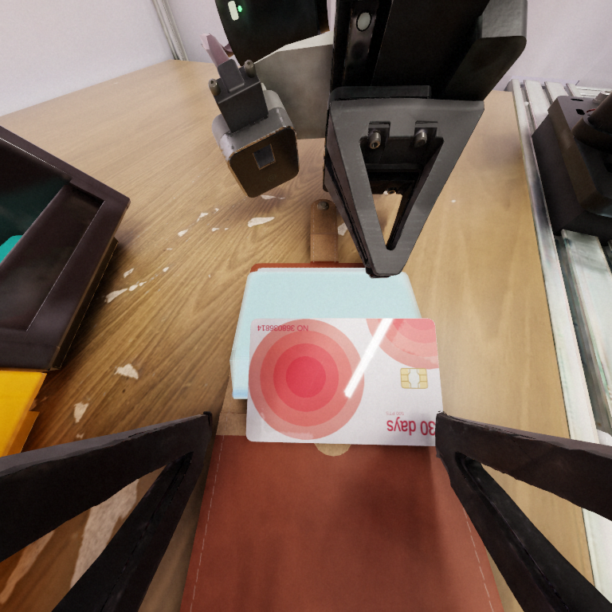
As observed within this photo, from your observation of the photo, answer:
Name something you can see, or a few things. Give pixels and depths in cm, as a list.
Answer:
- red white card (382, 386): 8.8 cm

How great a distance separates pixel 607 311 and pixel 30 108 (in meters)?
0.729

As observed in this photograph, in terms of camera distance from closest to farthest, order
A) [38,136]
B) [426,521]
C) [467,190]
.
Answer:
[426,521], [467,190], [38,136]

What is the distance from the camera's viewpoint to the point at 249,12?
0.118m

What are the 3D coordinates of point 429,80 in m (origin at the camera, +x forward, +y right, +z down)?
(0.086, 0.054, -0.098)

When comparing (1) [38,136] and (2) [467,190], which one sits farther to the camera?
(1) [38,136]

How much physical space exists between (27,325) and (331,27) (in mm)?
626

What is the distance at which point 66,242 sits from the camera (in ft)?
0.362

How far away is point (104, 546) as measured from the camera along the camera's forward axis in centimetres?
7.6

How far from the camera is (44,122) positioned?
28.9 centimetres

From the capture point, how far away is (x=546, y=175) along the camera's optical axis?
0.195 meters

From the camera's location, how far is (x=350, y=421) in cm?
8.6

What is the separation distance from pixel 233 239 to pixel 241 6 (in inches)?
5.16

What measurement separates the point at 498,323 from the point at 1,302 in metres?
0.246

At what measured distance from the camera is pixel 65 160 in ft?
0.754

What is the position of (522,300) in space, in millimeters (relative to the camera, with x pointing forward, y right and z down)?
(126, 137, -4)

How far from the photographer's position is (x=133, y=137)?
0.843 feet

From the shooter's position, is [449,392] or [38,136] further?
[38,136]
